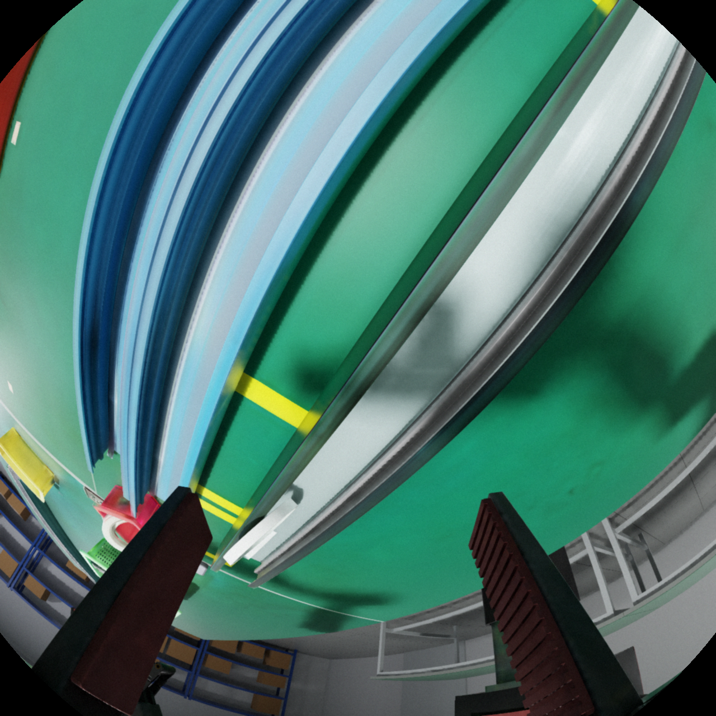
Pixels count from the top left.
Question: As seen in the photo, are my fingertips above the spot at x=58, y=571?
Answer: Yes.

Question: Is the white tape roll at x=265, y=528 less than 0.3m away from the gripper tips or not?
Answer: yes

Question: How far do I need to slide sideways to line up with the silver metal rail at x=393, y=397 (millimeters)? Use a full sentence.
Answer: The side-to-side move that centers the gripper on the silver metal rail at x=393, y=397 is 29mm right.

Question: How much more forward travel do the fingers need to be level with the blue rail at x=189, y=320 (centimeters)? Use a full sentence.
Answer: In the gripper's forward direction, the gap from the tips to the blue rail at x=189, y=320 measures 10.3cm.

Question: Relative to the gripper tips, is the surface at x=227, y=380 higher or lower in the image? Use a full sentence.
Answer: The surface at x=227, y=380 is higher in the image.

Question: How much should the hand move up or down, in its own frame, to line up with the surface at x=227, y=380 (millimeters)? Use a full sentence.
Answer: The up/down move of the end effector in its own frame that lines it up with the surface at x=227, y=380 is 21mm up.

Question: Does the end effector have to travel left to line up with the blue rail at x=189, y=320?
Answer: yes

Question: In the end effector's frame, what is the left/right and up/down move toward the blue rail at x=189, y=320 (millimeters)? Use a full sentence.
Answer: Aligning the claw with the blue rail at x=189, y=320 in gripper coordinates takes 106mm left and 49mm up.

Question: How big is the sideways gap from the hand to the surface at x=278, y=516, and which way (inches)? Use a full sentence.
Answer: Compared with the fingertips, the surface at x=278, y=516 sits off to the side by 2.2in left.

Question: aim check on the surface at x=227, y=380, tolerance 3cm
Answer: no

